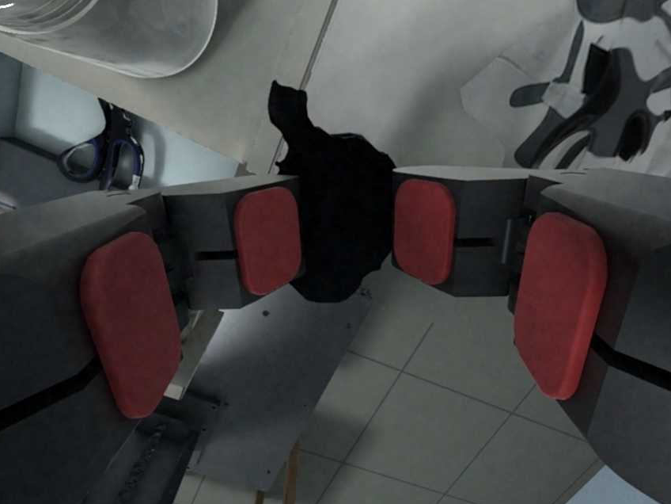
**Checking: how far is the spot at [557, 108] from my camera right now in centimetres?**
Approx. 22.8 cm.

**Along the viewing direction, how far away is the spot at [347, 250] in centimetres?**
Approx. 14.8 cm.

**Depth ordering question: the spot at [508, 154] in front of the spot at [324, 196] relative to the camera?**
No.

**Depth estimate for the spot at [398, 63], please. I need it in centimetres.**
Approx. 21.9 cm.

**Length of the straight line joining the spot at [449, 475] and the spot at [502, 218] in centimetres?**
Approx. 153.5 cm.

**How far is the spot at [398, 63] away from the spot at [324, 196] in centimetres?**
Approx. 12.3 cm.

